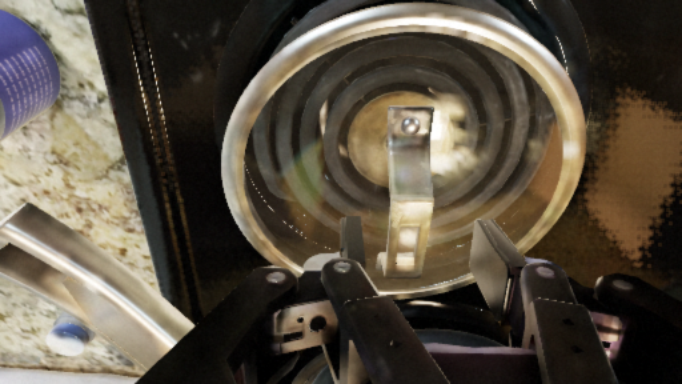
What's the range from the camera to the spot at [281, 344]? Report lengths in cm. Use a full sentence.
The distance between the lens and the spot at [281, 344] is 11.7 cm.
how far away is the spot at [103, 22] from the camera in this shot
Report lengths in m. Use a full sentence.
The spot at [103, 22] is at a depth of 0.189 m.
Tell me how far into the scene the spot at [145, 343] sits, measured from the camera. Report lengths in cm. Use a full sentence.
The distance from the camera to the spot at [145, 343] is 13.6 cm.
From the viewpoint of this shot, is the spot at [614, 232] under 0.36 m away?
Yes.
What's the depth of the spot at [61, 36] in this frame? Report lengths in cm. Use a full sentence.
From the lens, the spot at [61, 36] is about 25.1 cm away.
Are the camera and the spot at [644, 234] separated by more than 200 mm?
Yes.
